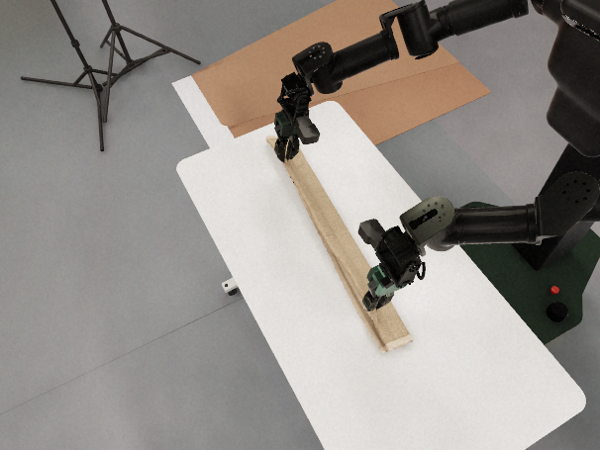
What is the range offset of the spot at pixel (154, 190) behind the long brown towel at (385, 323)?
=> about 1.31 m
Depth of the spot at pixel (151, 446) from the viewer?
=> about 1.92 m
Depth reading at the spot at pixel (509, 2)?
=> about 1.16 m
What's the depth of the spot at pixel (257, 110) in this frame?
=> about 2.85 m
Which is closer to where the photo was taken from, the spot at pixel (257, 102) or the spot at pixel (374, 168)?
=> the spot at pixel (374, 168)
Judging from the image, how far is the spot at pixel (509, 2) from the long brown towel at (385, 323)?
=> about 0.81 m
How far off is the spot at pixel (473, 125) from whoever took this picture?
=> about 2.71 m
